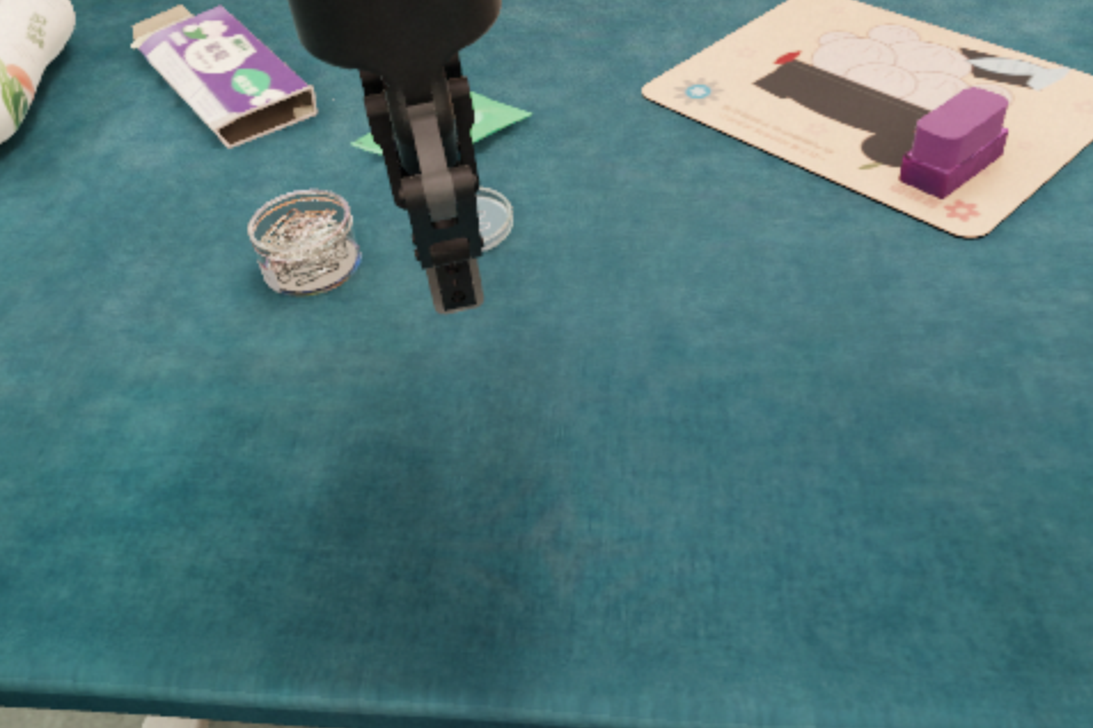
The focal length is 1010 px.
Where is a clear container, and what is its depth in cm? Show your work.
Pixel: (317, 278)
Edge pixels: (257, 259), (352, 227)
Apparent span = sqrt((352 - 257)^2 + (259 - 227)^2) = 100 px
Actual span: about 5.8 cm
Distance from the camera = focal length * actual span / apparent span = 1010 * 5.8 / 100 = 58.6 cm
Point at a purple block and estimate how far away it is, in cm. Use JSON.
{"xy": [942, 165], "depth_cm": 57.8}
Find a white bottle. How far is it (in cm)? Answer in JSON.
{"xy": [3, 62], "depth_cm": 73.9}
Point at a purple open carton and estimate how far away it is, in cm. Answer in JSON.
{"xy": [241, 111], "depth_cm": 71.5}
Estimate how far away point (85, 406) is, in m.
0.54
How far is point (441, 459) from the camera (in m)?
0.49
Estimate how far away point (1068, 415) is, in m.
0.47
